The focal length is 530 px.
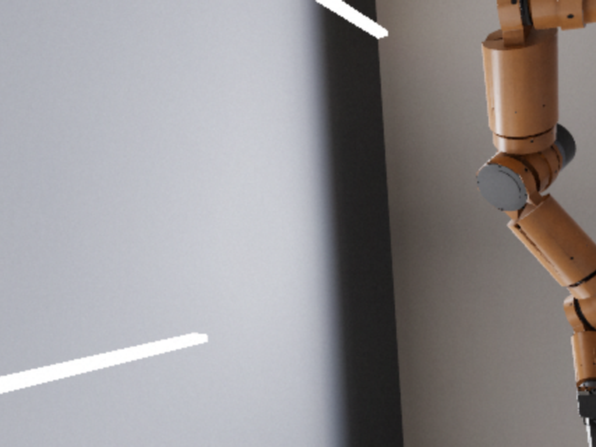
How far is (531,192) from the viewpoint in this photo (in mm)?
878

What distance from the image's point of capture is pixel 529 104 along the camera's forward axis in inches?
32.37

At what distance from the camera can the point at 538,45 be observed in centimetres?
77.3

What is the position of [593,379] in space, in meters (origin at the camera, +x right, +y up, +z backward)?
(0.465, -0.244, -0.839)

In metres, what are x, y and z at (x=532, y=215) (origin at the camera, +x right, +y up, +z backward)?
(0.382, 0.013, -0.869)

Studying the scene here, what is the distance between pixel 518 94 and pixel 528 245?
25.2cm

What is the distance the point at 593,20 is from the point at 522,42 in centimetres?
9.2

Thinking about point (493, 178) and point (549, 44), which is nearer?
point (549, 44)

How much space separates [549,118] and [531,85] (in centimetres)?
7.0

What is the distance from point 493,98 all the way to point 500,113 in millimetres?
27

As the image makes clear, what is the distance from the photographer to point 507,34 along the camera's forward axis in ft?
2.573

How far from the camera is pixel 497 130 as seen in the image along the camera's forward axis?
2.887 ft

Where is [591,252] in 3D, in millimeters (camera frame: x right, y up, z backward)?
(470, -46, -858)

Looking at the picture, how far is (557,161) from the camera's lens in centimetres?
90.2

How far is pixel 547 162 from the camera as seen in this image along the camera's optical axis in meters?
0.892

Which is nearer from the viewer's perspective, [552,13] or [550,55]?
[552,13]

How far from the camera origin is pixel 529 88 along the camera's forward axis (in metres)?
0.808

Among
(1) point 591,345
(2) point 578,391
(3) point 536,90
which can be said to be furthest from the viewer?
(1) point 591,345

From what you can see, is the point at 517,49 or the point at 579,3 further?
the point at 517,49

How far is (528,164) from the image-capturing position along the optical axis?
88.6 cm

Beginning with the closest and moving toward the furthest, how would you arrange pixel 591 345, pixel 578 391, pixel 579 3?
pixel 579 3, pixel 578 391, pixel 591 345

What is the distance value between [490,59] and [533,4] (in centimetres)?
10.4
